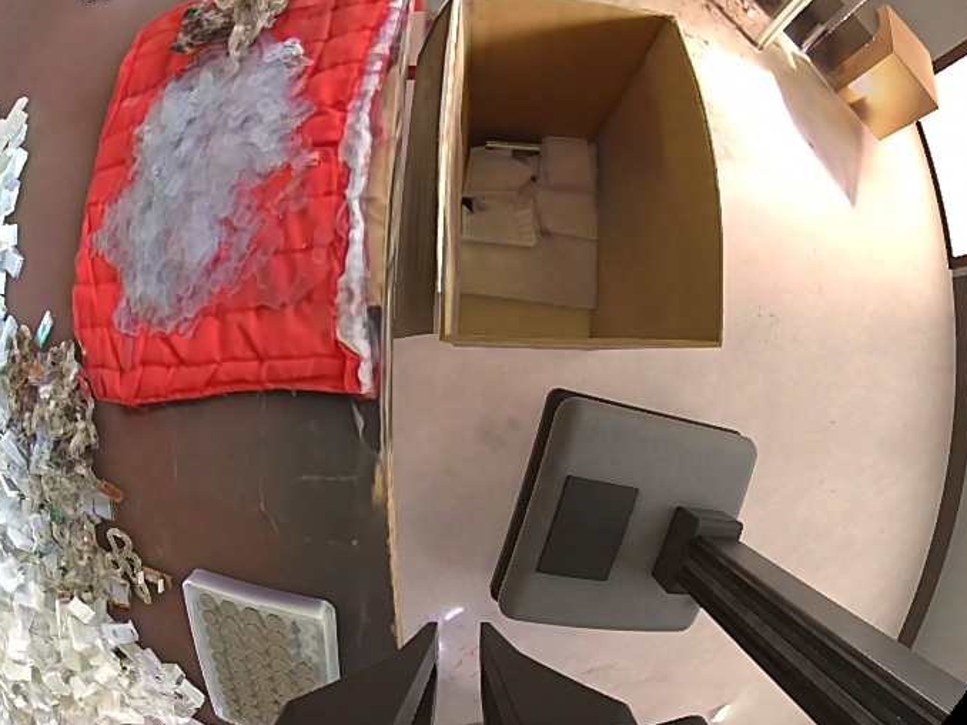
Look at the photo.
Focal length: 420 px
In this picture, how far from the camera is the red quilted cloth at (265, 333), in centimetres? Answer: 20.0
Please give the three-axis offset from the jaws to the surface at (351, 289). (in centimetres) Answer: left by 5.3 / up by 12.4 / forward by 8.2
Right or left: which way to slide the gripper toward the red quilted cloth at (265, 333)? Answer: left
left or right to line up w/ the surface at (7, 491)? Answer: left
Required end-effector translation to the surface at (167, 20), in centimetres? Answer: left by 23.2 / up by 35.2 / forward by 8.1
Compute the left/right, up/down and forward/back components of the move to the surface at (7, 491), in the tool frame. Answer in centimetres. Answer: left by 33.7 / down by 1.5 / forward by 5.4
